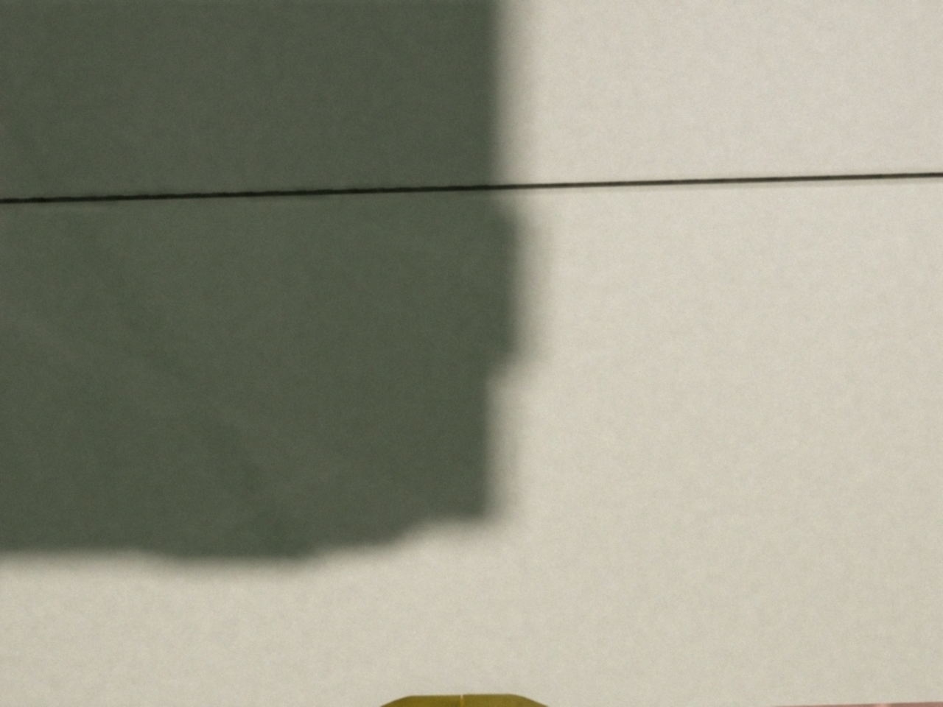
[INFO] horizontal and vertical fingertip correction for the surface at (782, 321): 0.04 m to the right, 0.02 m up.
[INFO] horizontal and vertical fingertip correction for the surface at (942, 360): 0.06 m to the right, 0.01 m up.
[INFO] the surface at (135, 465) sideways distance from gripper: 0.04 m to the left.
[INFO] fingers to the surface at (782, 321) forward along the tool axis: 0.05 m.
